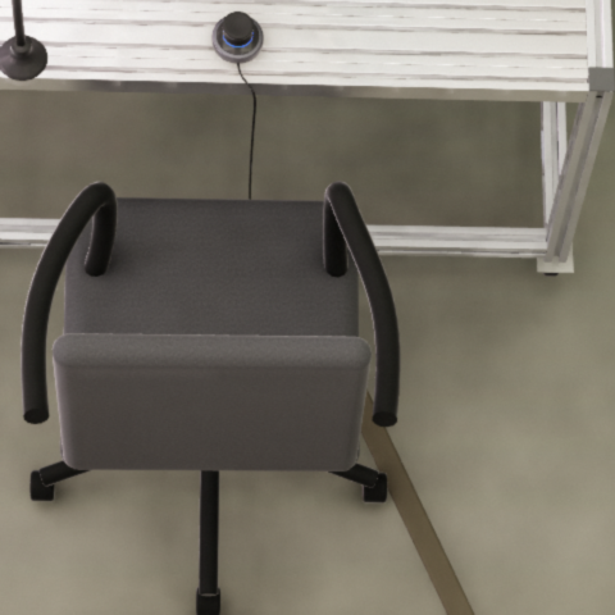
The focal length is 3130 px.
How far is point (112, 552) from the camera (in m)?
5.18
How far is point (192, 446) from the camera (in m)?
4.59
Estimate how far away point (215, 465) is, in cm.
467.5
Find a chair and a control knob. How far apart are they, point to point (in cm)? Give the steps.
Chair: at (255, 374), depth ~ 433.4 cm
Control knob: at (228, 40), depth ~ 469.0 cm
Gap in the image plane ~ 49.8 cm
Depth gap = 469.0 - 433.4 = 35.6 cm
Total distance = sqrt(gap in the image plane**2 + depth gap**2) = sqrt(49.8**2 + 35.6**2) = 61.2 cm
